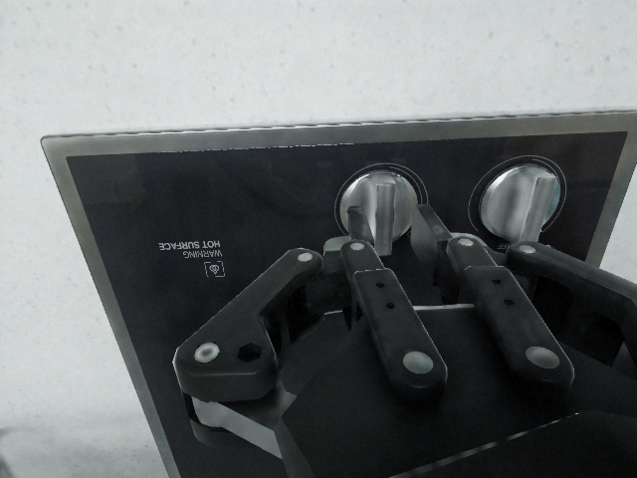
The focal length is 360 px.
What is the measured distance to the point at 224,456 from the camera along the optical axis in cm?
28.8

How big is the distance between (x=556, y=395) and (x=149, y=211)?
0.189 m

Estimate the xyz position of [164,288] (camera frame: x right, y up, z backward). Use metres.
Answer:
(-0.091, -0.029, -0.214)

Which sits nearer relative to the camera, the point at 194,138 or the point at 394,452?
the point at 394,452

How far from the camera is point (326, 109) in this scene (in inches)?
6.92

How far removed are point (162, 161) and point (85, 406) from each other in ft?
0.673

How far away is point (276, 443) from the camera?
0.252 ft

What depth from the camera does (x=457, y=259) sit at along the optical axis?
0.116 m

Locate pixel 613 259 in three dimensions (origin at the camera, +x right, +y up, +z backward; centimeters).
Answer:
(18.0, -1.2, -22.0)

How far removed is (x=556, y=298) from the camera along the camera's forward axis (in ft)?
0.389

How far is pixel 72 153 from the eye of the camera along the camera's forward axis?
178 millimetres

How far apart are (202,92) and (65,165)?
0.261ft

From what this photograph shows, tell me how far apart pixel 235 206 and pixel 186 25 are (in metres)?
0.085

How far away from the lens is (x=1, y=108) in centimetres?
17.2

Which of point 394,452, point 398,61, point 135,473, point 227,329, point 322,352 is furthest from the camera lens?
point 135,473

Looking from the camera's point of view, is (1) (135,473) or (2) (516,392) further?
(1) (135,473)

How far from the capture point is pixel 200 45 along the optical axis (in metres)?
0.162
